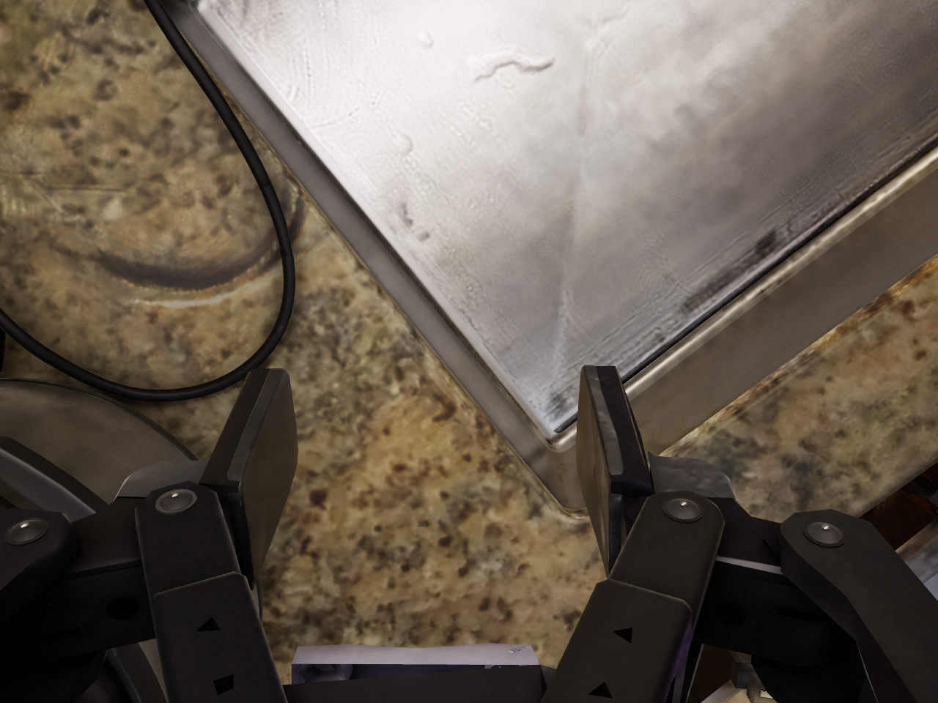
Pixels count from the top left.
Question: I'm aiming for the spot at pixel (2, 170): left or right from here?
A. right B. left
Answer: B. left

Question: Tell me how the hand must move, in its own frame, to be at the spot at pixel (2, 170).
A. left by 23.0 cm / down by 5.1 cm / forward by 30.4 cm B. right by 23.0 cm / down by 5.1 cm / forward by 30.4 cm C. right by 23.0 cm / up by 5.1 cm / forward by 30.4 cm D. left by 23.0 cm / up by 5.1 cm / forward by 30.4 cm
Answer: A. left by 23.0 cm / down by 5.1 cm / forward by 30.4 cm

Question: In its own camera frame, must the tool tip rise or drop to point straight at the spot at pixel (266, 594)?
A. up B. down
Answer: B. down

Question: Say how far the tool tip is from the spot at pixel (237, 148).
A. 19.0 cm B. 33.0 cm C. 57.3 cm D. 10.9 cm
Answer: B. 33.0 cm

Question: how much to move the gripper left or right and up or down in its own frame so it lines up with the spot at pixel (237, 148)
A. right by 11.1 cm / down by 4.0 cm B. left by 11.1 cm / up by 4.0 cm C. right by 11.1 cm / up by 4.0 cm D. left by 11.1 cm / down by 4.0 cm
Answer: D. left by 11.1 cm / down by 4.0 cm

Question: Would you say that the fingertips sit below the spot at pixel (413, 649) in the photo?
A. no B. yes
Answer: A. no

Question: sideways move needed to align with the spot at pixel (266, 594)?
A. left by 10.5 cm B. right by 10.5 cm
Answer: A. left by 10.5 cm

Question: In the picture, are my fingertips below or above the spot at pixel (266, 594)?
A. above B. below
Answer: A. above

